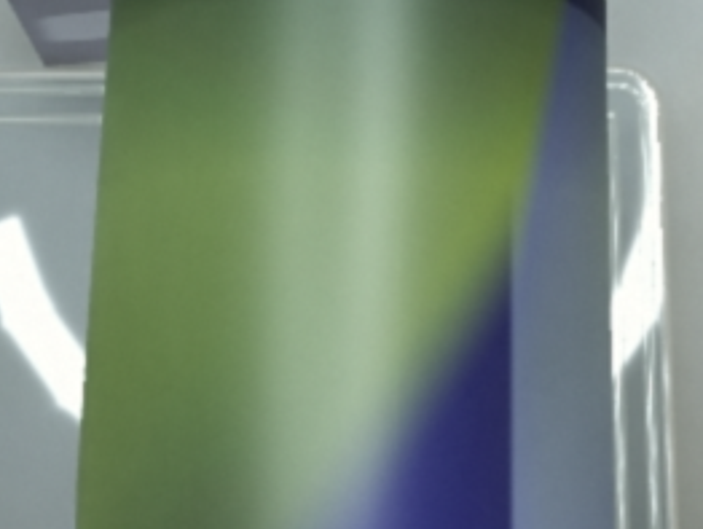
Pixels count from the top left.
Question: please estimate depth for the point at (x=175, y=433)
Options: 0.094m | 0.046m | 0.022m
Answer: 0.094m

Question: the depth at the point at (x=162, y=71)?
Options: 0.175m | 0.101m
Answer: 0.101m

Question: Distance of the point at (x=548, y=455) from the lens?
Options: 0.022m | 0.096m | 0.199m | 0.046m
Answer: 0.096m

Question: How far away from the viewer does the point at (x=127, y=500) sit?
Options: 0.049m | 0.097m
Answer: 0.097m

